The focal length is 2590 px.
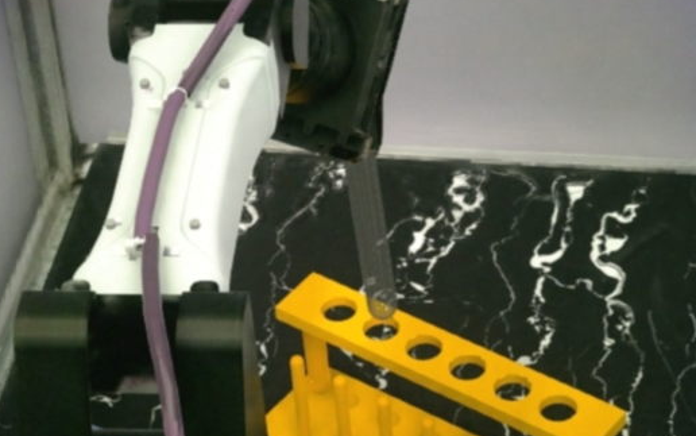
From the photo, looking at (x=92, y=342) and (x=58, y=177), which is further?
(x=58, y=177)

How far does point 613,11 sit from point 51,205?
1.404 ft

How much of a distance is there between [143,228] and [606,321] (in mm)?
702

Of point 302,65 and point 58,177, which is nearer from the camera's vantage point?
point 302,65

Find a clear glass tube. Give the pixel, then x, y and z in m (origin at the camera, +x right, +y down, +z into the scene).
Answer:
[375, 223], at (0.016, 0.003, 1.483)

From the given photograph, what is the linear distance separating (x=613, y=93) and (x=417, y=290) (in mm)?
222

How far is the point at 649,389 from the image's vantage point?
163.7 centimetres

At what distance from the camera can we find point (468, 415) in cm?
163.1

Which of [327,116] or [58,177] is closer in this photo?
[327,116]

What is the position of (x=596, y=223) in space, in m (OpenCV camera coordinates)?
(0.170, 0.004, 1.765)

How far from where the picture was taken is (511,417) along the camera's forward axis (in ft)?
4.92

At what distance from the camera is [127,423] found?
164.7 centimetres

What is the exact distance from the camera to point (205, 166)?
42.46 inches

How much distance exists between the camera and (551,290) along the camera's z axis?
1716 millimetres

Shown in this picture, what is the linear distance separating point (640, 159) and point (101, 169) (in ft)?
1.26

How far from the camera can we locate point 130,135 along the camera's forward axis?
1.10 m

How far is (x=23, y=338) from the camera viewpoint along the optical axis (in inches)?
39.64

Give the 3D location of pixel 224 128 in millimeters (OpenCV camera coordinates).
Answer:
(-52, -38, 1099)
